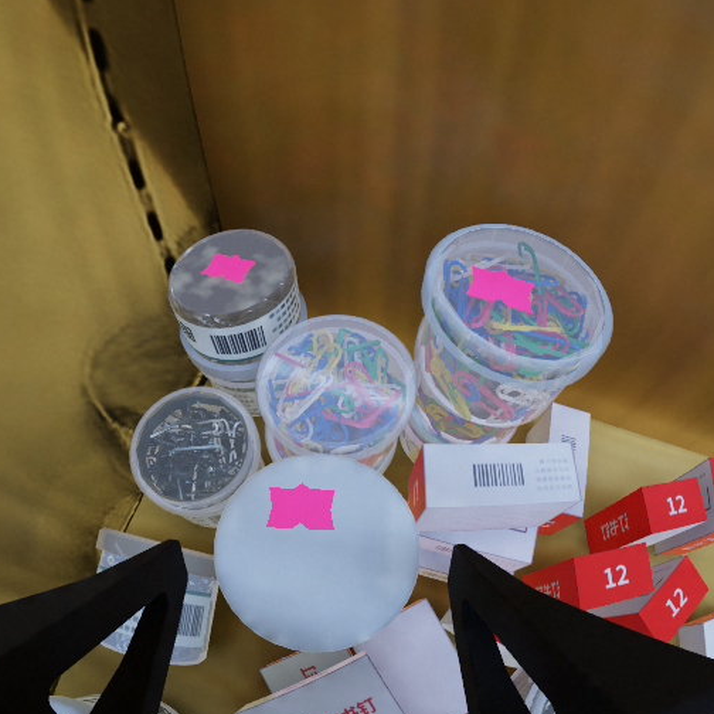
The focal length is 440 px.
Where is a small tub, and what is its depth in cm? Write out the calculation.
Pixel: (247, 272)
Opposite edges: (180, 325), (295, 267)
Size in pixels = √((295 − 180)² + (325 − 267)²) = 129 px
Actual size ≈ 5.0 cm
Distance = focal length × actual size / size in pixels = 440 × 5.0 / 129 = 17.1 cm
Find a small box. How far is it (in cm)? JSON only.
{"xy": [462, 499], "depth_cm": 12.2}
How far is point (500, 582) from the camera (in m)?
0.074
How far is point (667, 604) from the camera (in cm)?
11.7
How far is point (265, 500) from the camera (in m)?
0.119
